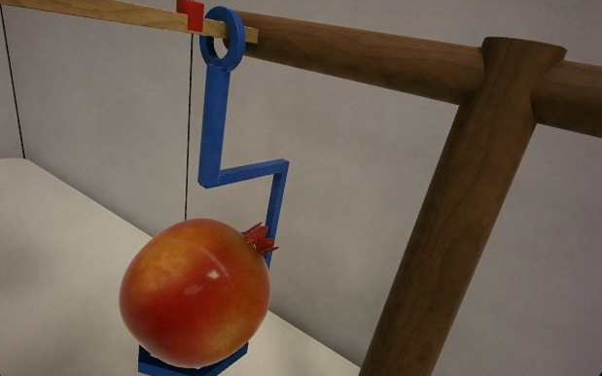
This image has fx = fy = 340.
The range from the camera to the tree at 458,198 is 11.9 centimeters.
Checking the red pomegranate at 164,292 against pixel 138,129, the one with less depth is the red pomegranate at 164,292.
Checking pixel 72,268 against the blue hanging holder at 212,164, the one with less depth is the blue hanging holder at 212,164.
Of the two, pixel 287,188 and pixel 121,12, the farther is pixel 287,188.
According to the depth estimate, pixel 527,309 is 24.0 centimeters from the camera.
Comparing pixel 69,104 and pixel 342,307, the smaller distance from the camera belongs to pixel 342,307.
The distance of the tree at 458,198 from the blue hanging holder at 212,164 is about 10.4 centimeters.
